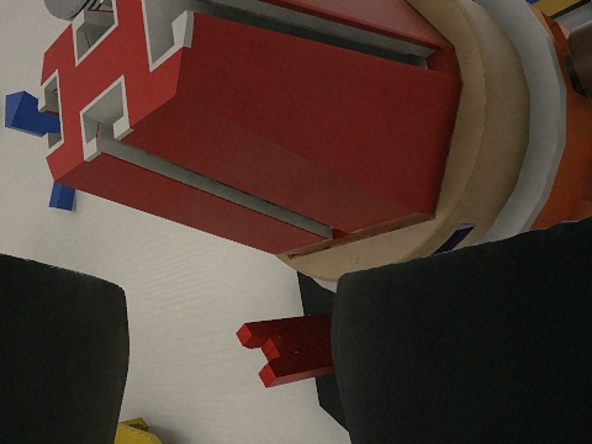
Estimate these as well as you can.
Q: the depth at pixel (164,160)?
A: Approx. 10.0 cm
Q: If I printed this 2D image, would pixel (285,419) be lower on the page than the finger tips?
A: Yes
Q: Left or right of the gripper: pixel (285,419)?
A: Right
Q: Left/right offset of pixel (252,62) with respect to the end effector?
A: Right: 0.3 cm
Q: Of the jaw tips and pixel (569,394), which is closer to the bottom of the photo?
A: Pixel (569,394)
